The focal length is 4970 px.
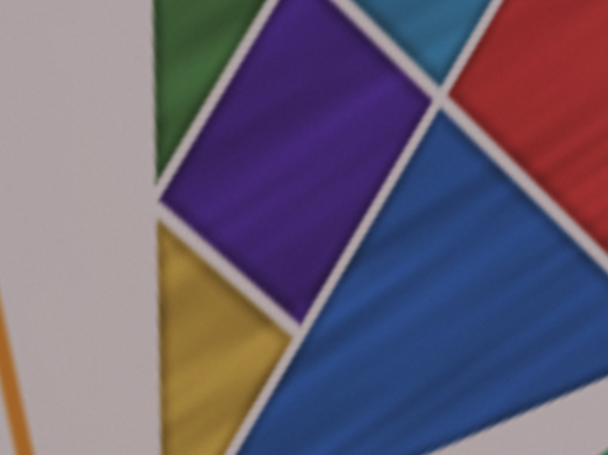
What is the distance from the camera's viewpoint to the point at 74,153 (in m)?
0.379

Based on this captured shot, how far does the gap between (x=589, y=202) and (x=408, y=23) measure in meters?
0.031

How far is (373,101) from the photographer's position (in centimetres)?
40.2

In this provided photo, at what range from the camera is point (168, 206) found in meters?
0.388

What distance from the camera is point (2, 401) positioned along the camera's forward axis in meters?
0.381

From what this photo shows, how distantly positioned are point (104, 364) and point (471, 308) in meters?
0.042

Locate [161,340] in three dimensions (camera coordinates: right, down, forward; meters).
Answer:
(-0.011, 0.009, 0.392)

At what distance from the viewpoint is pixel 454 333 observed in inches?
16.41

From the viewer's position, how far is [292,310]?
1.318 feet

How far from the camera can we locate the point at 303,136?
1.303 ft

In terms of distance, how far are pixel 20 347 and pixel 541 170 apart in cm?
5.9

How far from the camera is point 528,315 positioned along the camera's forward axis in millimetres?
423

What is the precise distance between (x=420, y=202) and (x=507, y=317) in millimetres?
17

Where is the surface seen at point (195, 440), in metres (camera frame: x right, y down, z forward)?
(-0.009, 0.017, 0.397)

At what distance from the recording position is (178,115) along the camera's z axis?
1.267 ft

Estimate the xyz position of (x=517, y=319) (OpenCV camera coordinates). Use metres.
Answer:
(0.018, 0.008, 0.422)
